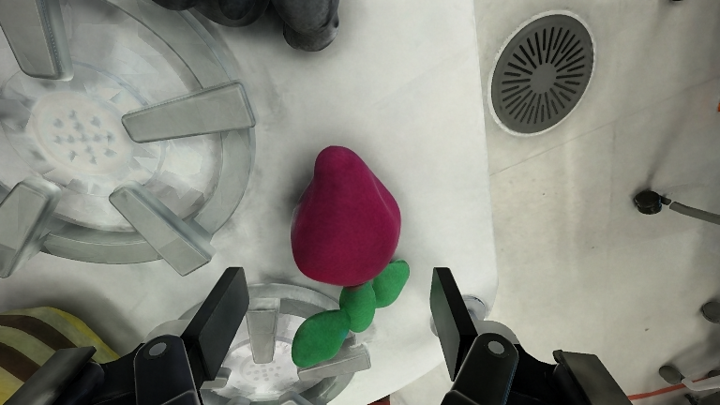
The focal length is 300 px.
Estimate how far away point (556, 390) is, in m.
0.08
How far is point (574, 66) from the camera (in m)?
0.62
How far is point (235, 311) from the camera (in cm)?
11.8
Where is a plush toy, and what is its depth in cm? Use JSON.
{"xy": [327, 213], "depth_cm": 12.4}
